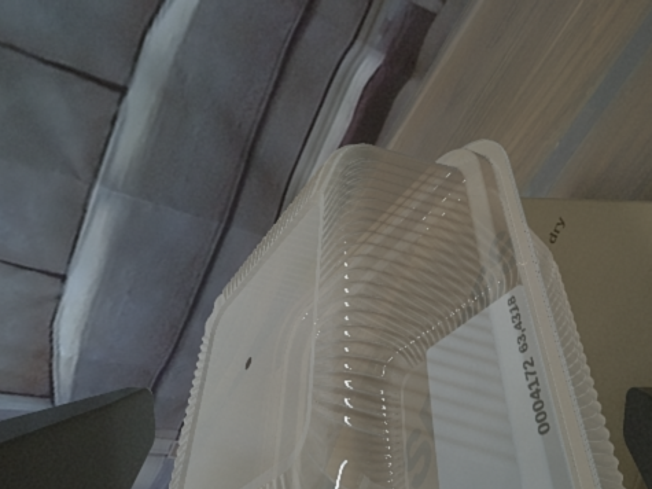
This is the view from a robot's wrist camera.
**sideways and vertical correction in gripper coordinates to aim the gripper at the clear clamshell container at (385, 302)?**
0.001 metres left, 0.018 metres up

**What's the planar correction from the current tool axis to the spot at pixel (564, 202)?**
0.063 metres right, 0.035 metres up

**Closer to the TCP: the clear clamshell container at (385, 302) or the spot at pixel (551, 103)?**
The clear clamshell container at (385, 302)

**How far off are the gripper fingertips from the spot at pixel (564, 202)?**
0.125 metres

